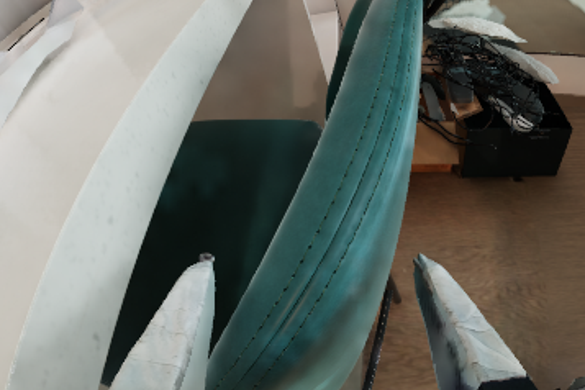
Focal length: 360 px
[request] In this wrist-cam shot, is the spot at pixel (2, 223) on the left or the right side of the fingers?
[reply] Left for the spot at pixel (2, 223).
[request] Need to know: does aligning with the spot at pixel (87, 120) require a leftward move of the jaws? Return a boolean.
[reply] true
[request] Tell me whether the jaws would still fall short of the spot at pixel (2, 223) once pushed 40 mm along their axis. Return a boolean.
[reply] false
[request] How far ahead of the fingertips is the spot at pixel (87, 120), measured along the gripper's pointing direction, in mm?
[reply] It's 61 mm.
